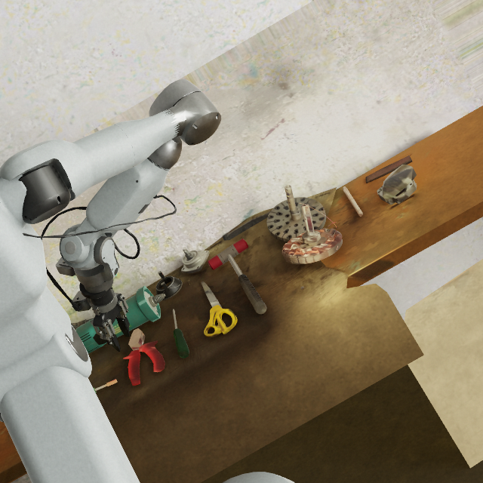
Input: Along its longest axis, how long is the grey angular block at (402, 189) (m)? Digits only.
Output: 0.1
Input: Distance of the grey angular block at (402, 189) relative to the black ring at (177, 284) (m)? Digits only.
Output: 0.6
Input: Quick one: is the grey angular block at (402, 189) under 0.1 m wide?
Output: yes
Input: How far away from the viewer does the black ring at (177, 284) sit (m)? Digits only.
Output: 3.0
